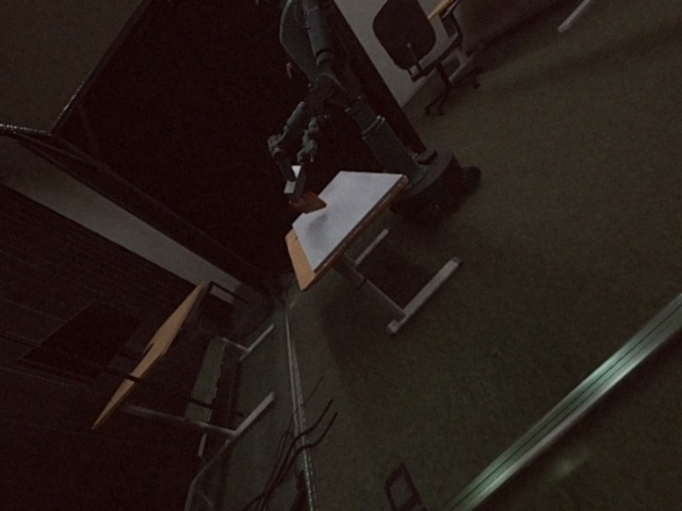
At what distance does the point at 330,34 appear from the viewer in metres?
0.99

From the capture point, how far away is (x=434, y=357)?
95.3 centimetres

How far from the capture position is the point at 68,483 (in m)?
1.21

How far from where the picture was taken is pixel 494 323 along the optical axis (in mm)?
872

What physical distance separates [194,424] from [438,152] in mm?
2294

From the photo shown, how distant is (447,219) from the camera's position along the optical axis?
1.41m

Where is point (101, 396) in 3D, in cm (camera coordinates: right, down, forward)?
(-164.5, 97.1, 154.2)

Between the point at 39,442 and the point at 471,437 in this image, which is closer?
the point at 471,437

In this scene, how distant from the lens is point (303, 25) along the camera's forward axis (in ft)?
2.99

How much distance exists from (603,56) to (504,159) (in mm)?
804

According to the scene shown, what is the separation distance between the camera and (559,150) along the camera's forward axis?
1.15 m

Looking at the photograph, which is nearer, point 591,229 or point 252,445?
point 591,229

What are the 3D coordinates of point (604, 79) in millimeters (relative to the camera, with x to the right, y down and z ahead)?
(1441, -963, 1224)

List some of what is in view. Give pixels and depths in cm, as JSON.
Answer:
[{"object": "white board", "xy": [353, 199], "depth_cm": 104.3}]

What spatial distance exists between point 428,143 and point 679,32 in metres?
1.40

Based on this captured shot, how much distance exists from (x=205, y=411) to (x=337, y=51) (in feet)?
7.34

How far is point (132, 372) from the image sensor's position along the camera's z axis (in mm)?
1415

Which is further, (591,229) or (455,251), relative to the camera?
(455,251)
